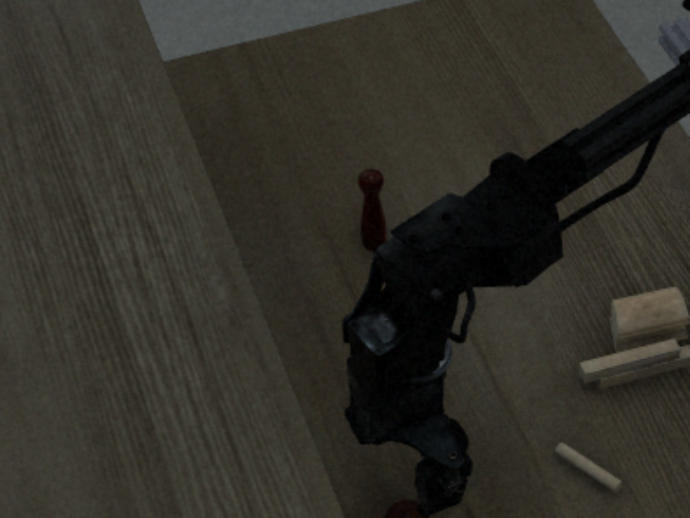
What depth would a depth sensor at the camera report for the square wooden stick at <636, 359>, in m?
Close to 1.109 m.
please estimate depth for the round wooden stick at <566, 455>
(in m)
The depth is 1.073 m.
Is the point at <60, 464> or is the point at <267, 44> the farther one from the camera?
Probably the point at <267, 44>.
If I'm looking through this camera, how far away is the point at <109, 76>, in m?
It's about 1.167 m away.
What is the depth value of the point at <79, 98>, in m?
Depth: 1.152 m.
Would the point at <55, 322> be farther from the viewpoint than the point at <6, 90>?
Nope.
